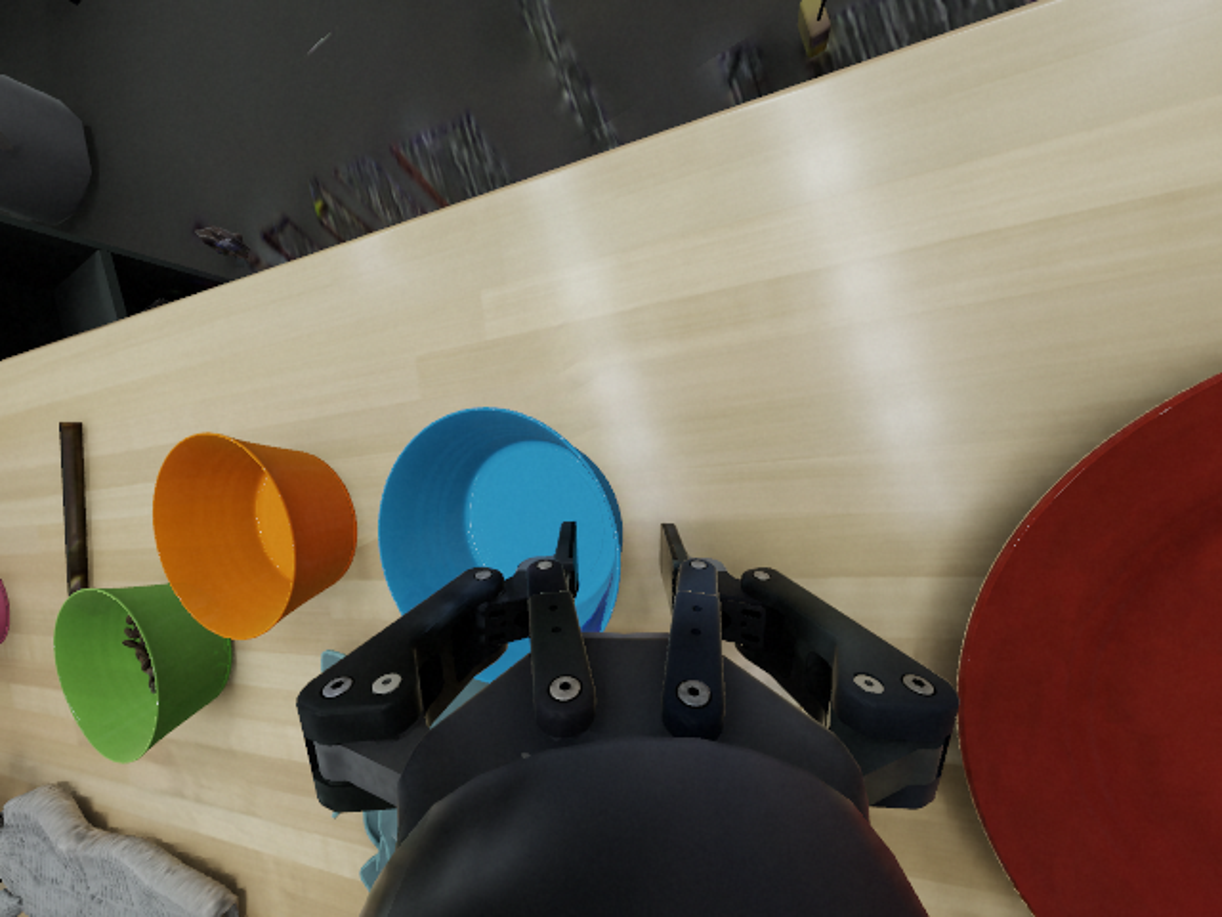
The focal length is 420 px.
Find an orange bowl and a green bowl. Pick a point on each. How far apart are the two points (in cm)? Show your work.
Orange bowl: pixel (245, 503), depth ≈ 28.7 cm
Green bowl: pixel (84, 660), depth ≈ 31.2 cm
Gap across the image ≈ 18.3 cm
Depth gap = 31.2 − 28.7 = 2.5 cm
Straight-line distance = √(gap across the image² + depth gap²) = √(18.3² + 2.5²) = 18.5 cm
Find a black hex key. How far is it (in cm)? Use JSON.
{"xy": [67, 432], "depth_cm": 34.9}
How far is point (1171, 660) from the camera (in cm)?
14.6
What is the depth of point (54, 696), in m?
0.41
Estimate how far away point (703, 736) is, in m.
0.08
